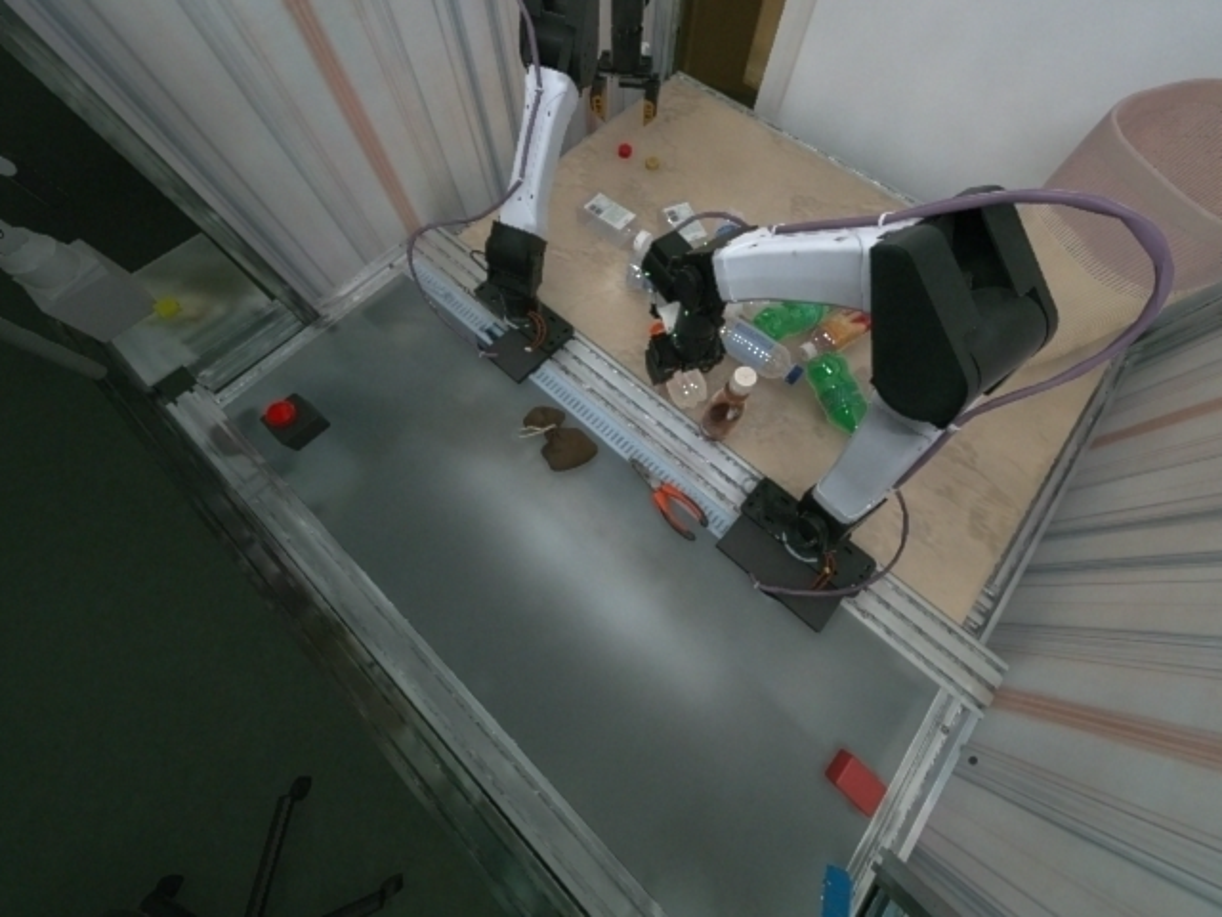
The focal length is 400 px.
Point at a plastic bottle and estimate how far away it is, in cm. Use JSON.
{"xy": [615, 224], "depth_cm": 77.9}
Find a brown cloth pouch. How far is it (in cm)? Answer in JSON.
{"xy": [579, 449], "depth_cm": 64.9}
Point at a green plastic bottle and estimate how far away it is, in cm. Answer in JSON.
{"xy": [841, 402], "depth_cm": 63.6}
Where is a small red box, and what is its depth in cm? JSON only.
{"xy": [856, 780], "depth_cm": 49.1}
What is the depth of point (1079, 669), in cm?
48.5
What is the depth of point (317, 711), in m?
1.221
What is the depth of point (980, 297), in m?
0.270
